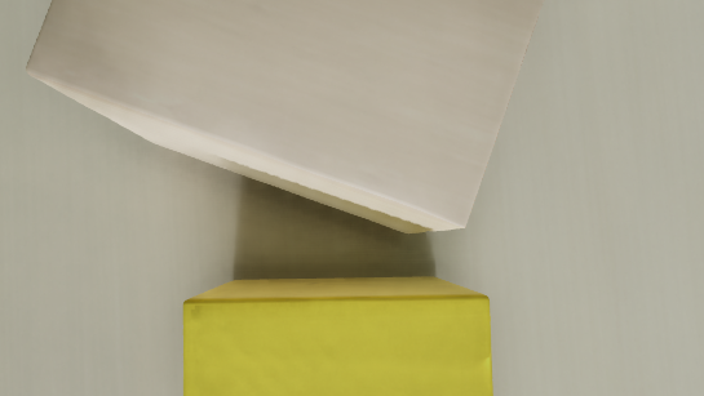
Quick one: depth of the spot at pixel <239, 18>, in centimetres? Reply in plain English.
Measured from the camera, the spot at pixel <239, 18> is 11 cm away.
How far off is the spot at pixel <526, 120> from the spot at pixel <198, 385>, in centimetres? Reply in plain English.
As the crow flies, the spot at pixel <198, 385> to the spot at pixel <526, 120> is 12 cm.
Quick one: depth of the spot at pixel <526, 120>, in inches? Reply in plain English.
The spot at pixel <526, 120> lies at roughly 7 in from the camera.
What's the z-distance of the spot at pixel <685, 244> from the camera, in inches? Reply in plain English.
Looking through the camera, the spot at pixel <685, 244> is about 7 in away.
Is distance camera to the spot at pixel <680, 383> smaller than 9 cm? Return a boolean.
false
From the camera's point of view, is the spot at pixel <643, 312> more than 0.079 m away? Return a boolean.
true
